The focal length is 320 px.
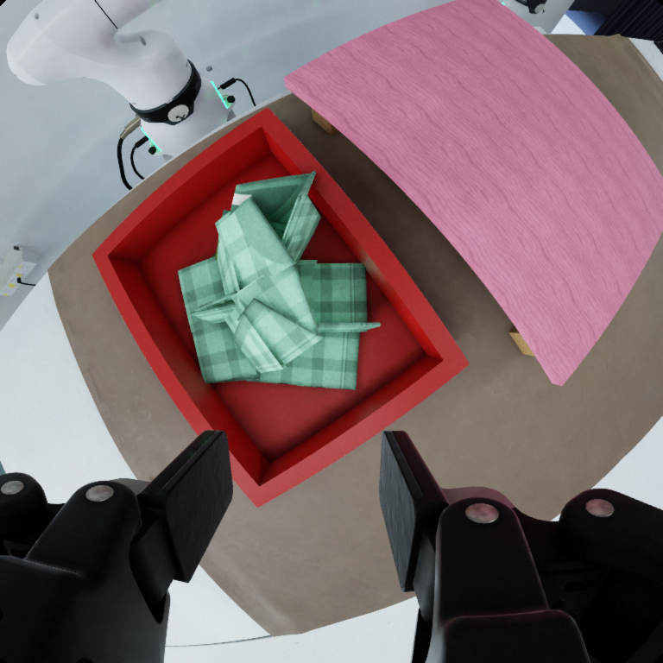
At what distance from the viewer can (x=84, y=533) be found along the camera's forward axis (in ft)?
0.086

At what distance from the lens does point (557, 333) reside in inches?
11.52

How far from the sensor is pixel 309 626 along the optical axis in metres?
0.404

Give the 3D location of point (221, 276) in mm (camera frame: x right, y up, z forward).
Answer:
(-132, 66, 366)

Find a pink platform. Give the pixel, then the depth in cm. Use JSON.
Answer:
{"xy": [572, 241], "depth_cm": 28.9}

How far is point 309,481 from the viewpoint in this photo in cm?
39.9

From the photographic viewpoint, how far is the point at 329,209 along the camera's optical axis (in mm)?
333

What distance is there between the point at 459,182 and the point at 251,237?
220mm

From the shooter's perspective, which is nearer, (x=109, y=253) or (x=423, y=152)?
(x=423, y=152)

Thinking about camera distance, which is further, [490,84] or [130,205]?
[130,205]

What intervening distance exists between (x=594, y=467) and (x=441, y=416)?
33.1cm

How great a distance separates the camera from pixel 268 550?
404 mm

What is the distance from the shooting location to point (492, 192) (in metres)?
0.291

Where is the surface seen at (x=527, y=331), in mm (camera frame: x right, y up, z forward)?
(207, 0, 294)

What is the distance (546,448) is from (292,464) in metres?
0.379

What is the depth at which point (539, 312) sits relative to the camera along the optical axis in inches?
11.52

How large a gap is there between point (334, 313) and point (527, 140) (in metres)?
0.326
